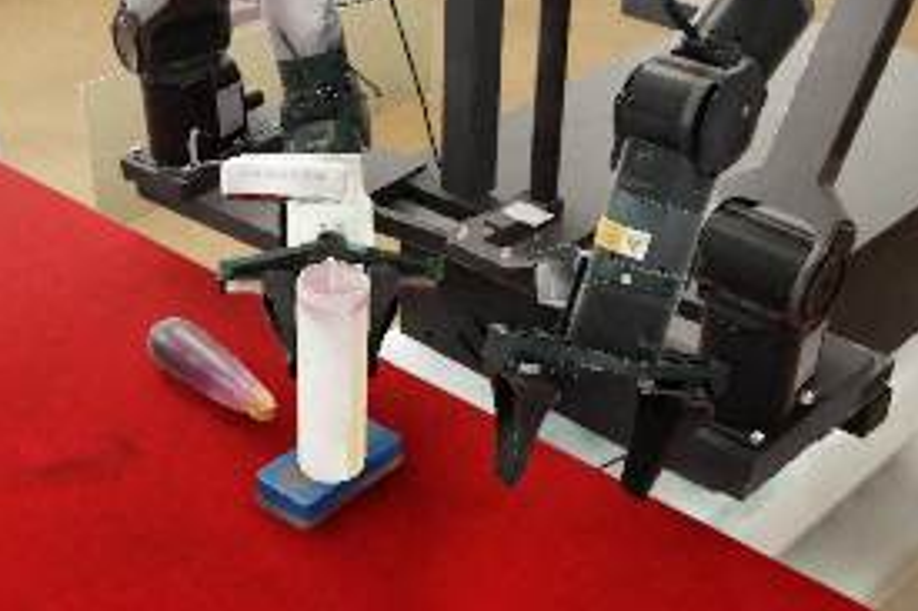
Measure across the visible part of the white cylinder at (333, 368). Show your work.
Real span ~ 4.8 cm
Opposite edges: (297, 368), (366, 368)
Span in pixels = 366 - 297 = 69 px
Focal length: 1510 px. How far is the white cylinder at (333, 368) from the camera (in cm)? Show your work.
Depth = focal length * real span / span in pixels = 1510 * 4.8 / 69 = 105.0 cm
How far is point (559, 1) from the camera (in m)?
1.25
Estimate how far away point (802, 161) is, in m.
1.00
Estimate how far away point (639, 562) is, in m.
1.08
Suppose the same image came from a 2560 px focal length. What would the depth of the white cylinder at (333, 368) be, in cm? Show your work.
Depth = focal length * real span / span in pixels = 2560 * 4.8 / 69 = 178.1 cm
